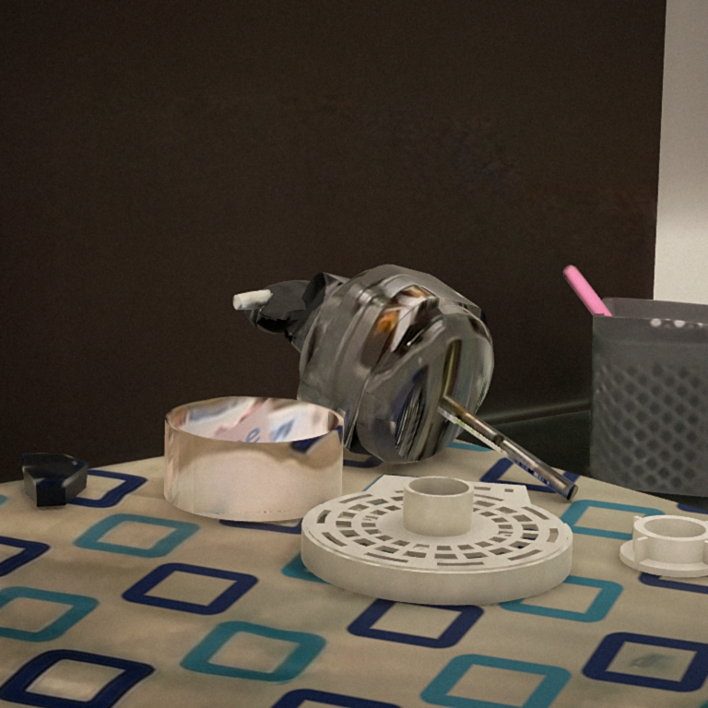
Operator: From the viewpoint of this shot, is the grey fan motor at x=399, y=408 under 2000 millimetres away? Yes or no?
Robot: Yes.
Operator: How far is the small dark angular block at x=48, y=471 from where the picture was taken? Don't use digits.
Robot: Nine hundred forty-one millimetres.
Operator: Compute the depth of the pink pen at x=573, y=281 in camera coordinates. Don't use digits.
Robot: One thousand four hundred eighteen millimetres.
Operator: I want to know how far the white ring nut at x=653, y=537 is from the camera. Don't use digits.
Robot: Eight hundred seventy-two millimetres.
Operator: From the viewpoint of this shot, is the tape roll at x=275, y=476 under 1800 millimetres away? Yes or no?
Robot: Yes.
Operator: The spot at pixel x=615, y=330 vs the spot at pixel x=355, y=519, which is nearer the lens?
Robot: The spot at pixel x=355, y=519.
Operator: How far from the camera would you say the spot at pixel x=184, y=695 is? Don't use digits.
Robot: Seven hundred thirty-two millimetres.
